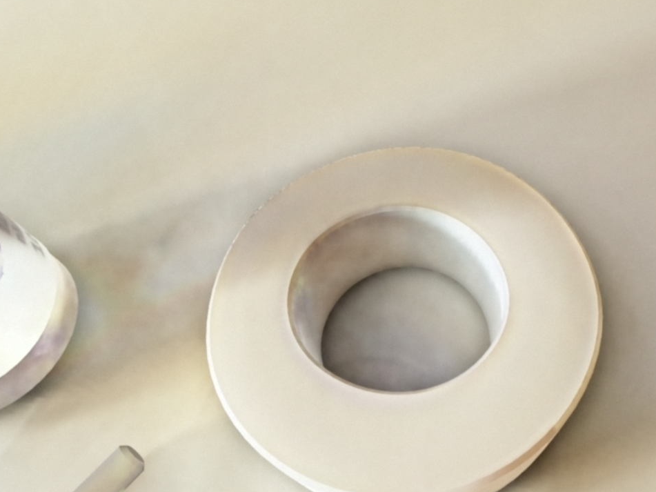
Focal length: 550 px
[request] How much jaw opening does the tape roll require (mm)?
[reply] 68
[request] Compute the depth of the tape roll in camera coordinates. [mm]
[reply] 94
